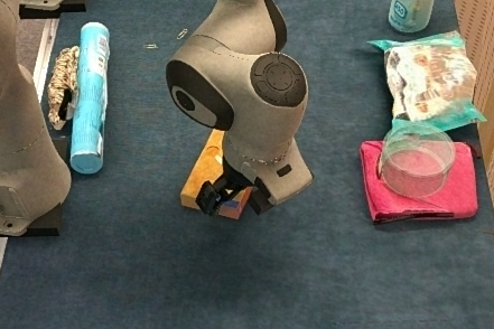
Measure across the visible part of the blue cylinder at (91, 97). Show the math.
Real span ≈ 5.3 cm
Edge pixels: (76, 96), (107, 99)
Span in the image = √((107 - 76)² + (99 - 96)²) = 31 px
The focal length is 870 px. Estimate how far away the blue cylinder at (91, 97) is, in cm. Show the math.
Distance = focal length · real span / span in the image = 870 · 5.3 / 31 = 148.7 cm
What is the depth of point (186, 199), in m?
1.315
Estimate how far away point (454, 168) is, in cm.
133.4
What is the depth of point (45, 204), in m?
1.290
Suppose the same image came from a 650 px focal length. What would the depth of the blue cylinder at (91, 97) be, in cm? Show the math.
Distance = focal length · real span / span in the image = 650 · 5.3 / 31 = 111.1 cm
